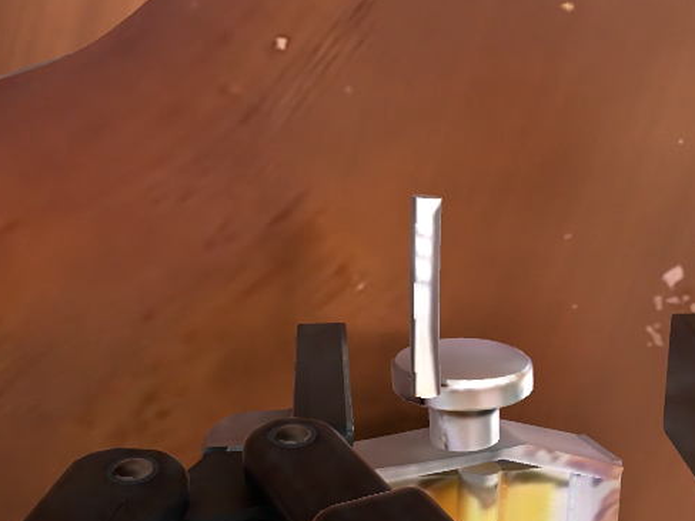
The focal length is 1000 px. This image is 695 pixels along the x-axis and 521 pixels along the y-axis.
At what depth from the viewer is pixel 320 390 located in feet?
0.458

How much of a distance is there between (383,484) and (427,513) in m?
0.013

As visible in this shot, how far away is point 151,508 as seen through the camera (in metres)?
0.110

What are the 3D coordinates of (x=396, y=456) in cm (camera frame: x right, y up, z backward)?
(1.3, -5.3, -27.0)

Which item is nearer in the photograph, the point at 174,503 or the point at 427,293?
the point at 174,503

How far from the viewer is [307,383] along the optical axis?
0.466 feet

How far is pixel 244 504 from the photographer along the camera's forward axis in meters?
0.117

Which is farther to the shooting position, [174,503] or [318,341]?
[318,341]

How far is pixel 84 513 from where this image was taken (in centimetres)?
10.8

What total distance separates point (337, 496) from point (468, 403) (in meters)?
0.139

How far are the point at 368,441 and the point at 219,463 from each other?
161 mm

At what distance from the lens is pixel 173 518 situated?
4.42 inches

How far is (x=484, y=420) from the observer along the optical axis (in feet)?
0.841

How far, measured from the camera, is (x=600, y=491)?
273mm

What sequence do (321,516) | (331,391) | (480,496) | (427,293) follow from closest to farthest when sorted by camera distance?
(321,516)
(331,391)
(427,293)
(480,496)

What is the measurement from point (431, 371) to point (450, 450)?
31 millimetres

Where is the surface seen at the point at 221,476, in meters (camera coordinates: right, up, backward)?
(-0.015, -0.026, -0.124)

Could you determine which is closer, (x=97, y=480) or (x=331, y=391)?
(x=97, y=480)

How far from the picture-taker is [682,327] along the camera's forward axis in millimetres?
161

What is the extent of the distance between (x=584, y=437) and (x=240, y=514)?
0.192m

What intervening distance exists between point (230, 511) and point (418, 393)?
0.125 meters

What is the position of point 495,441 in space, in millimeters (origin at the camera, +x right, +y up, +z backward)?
(39, -48, -262)

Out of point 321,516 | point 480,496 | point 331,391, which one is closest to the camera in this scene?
point 321,516
